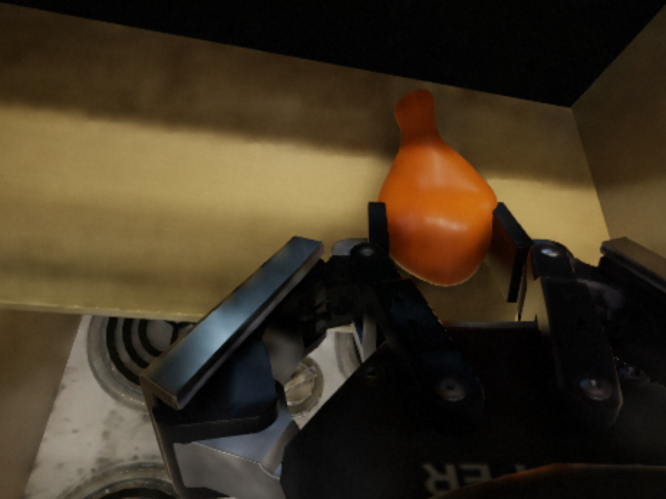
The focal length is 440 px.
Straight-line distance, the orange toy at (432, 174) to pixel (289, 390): 0.266m.
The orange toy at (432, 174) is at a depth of 0.157m.
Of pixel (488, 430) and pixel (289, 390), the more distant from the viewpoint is pixel (289, 390).
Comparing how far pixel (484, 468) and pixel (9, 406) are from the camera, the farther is pixel (9, 406).
